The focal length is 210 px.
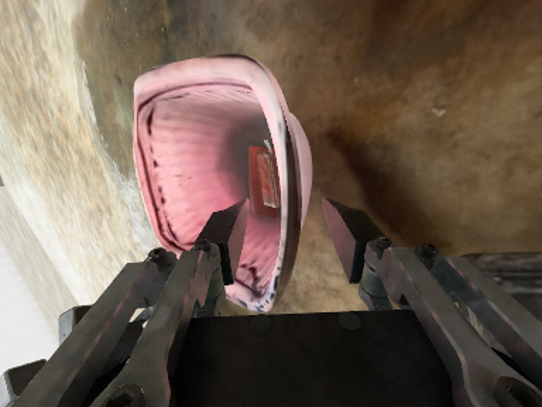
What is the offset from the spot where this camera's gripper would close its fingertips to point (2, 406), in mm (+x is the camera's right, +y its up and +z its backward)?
(-325, -239, -129)

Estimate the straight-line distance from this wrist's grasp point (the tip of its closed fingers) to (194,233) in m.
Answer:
0.202

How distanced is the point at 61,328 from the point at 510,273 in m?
0.467

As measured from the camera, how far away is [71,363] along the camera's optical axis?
0.035 metres

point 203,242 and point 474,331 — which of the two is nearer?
point 474,331

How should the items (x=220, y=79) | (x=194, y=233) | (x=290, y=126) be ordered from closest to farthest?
(x=290, y=126), (x=220, y=79), (x=194, y=233)

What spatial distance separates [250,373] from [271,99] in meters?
0.128

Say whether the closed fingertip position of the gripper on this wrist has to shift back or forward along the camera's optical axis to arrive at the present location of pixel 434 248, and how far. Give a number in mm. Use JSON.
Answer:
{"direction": "back", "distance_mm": 72}

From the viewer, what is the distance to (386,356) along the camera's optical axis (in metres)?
0.038

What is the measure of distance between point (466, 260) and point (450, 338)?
0.090 feet

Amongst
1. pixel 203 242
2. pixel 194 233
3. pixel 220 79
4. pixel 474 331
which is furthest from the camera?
pixel 194 233

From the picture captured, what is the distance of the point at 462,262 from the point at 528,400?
1.24 inches

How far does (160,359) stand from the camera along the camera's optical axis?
3.5cm

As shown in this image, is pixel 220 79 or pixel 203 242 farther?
pixel 220 79

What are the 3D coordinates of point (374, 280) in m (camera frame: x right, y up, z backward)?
(0.035, -0.026, -0.070)

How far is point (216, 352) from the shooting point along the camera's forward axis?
4.2 cm

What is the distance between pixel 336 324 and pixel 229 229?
2.14 inches

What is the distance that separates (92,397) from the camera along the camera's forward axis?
3.7 cm

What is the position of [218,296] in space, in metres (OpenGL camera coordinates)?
(-0.019, -0.033, -0.076)

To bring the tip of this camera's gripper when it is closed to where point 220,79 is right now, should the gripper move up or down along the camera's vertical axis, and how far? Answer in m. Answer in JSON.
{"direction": "up", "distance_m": 0.093}

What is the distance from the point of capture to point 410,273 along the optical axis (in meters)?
0.049

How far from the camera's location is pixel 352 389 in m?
0.034

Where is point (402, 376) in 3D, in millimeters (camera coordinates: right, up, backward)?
(23, -30, -35)

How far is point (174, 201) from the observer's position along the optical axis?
0.282m

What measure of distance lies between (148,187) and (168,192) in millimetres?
23

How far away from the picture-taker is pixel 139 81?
0.680 ft

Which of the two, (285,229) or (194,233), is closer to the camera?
(285,229)
